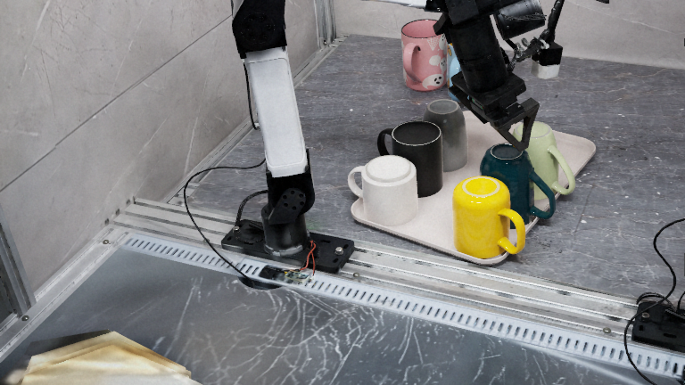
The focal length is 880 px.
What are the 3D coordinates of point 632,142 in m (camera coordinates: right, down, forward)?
(0.498, -0.086, 1.505)

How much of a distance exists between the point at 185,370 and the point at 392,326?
27.5cm

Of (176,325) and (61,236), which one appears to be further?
(61,236)

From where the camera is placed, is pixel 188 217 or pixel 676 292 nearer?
pixel 676 292

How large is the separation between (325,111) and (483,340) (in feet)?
2.272

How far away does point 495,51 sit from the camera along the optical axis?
1.164 meters

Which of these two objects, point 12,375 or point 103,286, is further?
point 103,286

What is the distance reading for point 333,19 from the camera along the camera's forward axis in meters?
2.013

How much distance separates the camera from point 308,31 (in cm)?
198.2

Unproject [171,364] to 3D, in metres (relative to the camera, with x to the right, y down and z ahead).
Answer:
(-0.215, 0.217, 1.106)

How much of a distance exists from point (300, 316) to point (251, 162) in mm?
433

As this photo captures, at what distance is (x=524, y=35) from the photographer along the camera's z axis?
6.060 ft

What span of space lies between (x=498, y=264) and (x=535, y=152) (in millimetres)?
192

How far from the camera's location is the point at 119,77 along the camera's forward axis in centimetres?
141.1

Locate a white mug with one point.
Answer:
(386, 175)

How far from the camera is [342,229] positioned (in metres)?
1.365

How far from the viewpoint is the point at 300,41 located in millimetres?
1954

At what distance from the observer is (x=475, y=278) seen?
1.240 metres

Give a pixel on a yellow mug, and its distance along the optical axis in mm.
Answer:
[482,210], 1223 mm
